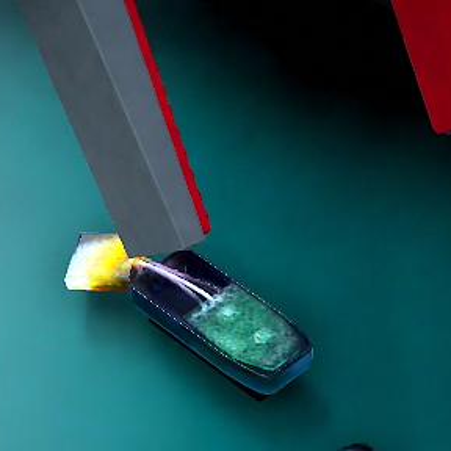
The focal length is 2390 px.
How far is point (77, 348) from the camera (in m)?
0.566
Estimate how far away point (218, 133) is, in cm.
62.3
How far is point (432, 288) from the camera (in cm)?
57.9
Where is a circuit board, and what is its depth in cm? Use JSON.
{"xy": [226, 315], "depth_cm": 55.3}
